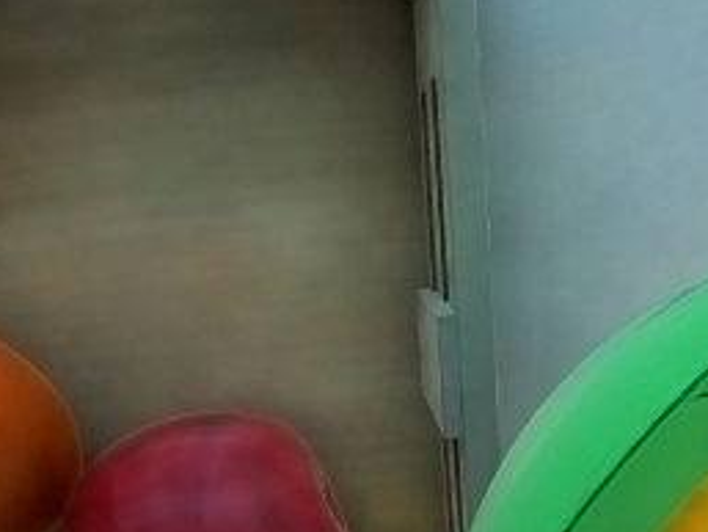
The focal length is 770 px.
- What's the straight distance from the orange fruit at <6, 458> over to pixel <488, 152>?
- roughly 158 millimeters
- Estimate the real-world distance between pixel <45, 508> and pixel <679, 177>.
- roughly 210 millimeters
- Estimate the camera's range to the orange fruit at <6, 458>.
- roughly 168 millimeters
- Need depth of pixel <679, 177> from the camera.
- roughly 228 millimeters
- Distance of pixel <45, 508> from the lens?
- roughly 180 millimeters
